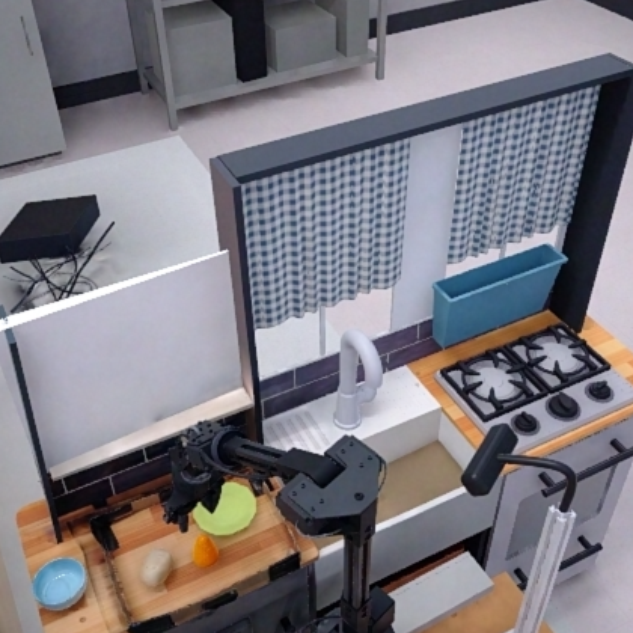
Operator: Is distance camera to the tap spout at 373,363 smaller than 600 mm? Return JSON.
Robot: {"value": false}
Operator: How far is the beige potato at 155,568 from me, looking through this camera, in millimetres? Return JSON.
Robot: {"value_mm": 1116}
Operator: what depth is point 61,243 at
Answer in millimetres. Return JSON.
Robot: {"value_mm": 2595}
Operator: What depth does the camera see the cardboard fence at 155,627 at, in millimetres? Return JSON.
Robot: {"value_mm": 1083}
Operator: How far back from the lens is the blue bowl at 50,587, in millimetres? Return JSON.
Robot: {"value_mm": 1133}
